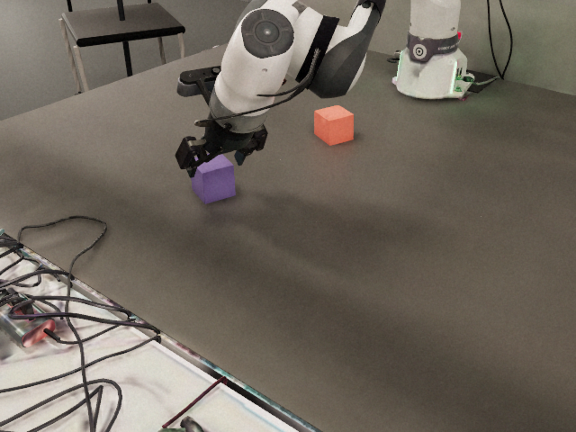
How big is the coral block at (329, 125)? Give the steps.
True size ≈ 8.4 cm
Opposite edges: (314, 125), (353, 125)
Size in the image = 353 - 314 = 39 px
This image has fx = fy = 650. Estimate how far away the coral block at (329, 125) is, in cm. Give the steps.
Distance = focal length · true size / size in the image = 650 · 8.4 / 39 = 140.0 cm
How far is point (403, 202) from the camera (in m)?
1.146
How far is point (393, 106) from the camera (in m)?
1.509
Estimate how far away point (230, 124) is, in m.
0.932
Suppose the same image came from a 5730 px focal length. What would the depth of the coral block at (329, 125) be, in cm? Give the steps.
Distance = focal length · true size / size in the image = 5730 · 8.4 / 39 = 1234.2 cm
